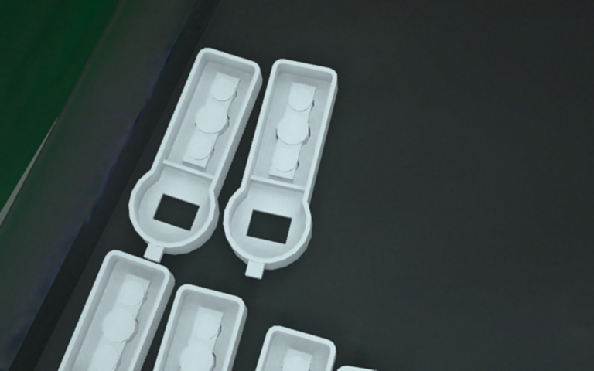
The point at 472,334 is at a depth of 26 centimetres.
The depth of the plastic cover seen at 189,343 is 26 centimetres.
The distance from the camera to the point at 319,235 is 27 centimetres.
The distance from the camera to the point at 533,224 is 27 centimetres.
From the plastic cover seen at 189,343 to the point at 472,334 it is 7 centimetres.
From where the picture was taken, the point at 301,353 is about 26 centimetres away.
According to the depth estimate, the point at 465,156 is 28 centimetres from the camera.
